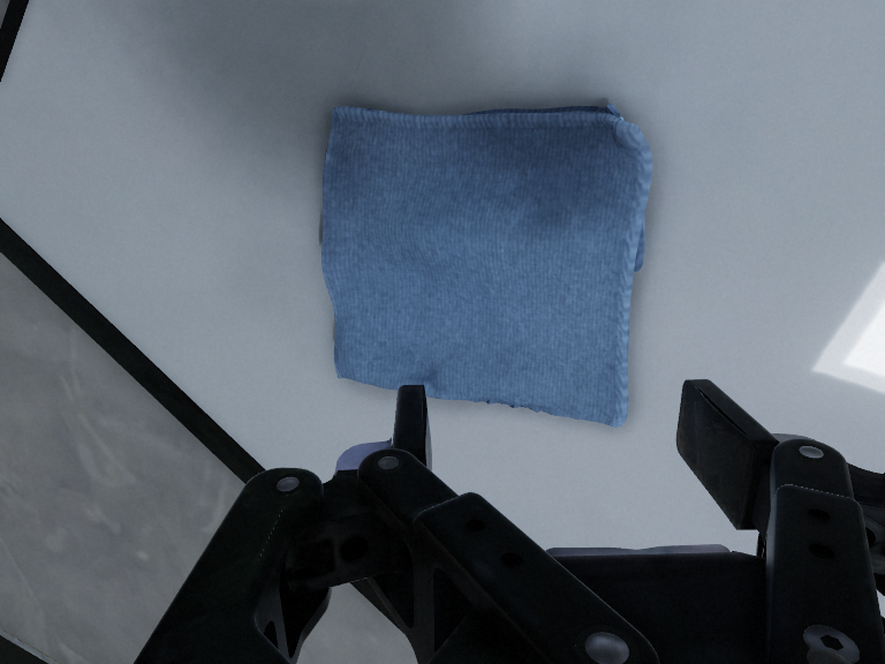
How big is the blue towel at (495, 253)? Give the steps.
True span ≈ 15.1 cm
Edge pixels: (322, 238), (640, 267)
Apparent span = sqrt((640 - 322)^2 + (267 - 238)^2) = 319 px
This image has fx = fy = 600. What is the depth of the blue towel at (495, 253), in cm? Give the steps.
Depth = focal length * true span / apparent span = 600 * 15.1 / 319 = 28.4 cm
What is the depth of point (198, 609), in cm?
8.1
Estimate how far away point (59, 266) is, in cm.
38.5
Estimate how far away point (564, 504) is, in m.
0.328
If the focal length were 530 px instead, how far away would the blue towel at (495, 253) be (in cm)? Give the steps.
Depth = focal length * true span / apparent span = 530 * 15.1 / 319 = 25.1 cm
